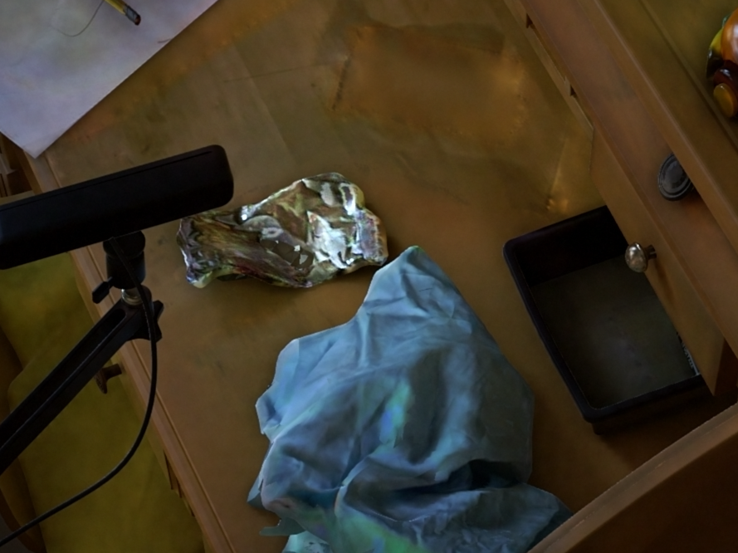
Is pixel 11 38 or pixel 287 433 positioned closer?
pixel 287 433

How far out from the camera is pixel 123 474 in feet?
8.18

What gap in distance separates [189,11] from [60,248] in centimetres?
56.2

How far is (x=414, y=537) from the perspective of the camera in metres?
2.04

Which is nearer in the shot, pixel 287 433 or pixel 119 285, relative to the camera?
pixel 119 285

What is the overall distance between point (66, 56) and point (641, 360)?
1.804 ft

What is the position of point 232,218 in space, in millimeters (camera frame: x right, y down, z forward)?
(-108, -46, 2333)

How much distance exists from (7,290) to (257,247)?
1.290 feet

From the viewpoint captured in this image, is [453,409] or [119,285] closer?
[119,285]

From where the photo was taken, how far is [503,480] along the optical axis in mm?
2142

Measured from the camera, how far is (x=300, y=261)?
2314 millimetres

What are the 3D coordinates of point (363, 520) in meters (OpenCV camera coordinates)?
(-0.004, 0.169, 2.044)

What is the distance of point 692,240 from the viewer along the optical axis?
6.149 ft

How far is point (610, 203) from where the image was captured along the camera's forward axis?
213.3 centimetres

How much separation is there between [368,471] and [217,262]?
0.881ft

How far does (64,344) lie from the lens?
2.55 metres

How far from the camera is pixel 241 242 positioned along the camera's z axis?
7.599 ft

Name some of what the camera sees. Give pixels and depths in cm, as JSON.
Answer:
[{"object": "shiny foil wrapper", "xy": [324, 212], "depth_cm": 232.2}]
